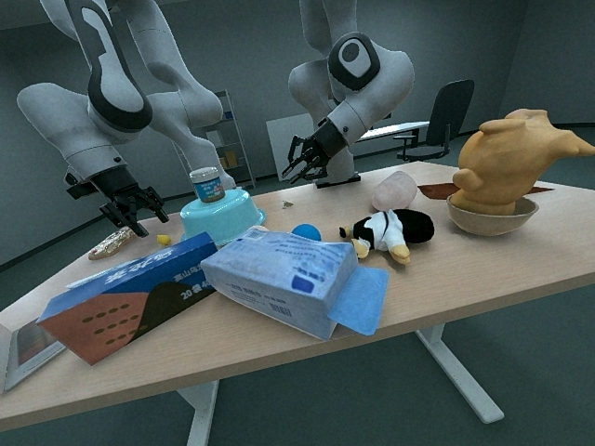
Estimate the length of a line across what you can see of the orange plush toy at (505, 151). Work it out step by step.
True size ≈ 12.0 cm
Opposite edges: (484, 122), (531, 187)
Apparent size = sqrt((531 - 484)^2 + (187 - 122)^2) = 80 px
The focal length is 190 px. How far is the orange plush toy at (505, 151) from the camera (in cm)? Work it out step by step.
Distance from the camera = focal length * true size / apparent size = 190 * 12.0 / 80 = 28.5 cm
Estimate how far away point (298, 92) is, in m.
0.59
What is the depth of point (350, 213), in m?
0.50
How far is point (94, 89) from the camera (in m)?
0.36
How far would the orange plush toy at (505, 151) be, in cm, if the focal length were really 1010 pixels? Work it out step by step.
Distance from the camera = focal length * true size / apparent size = 1010 * 12.0 / 80 = 151.5 cm
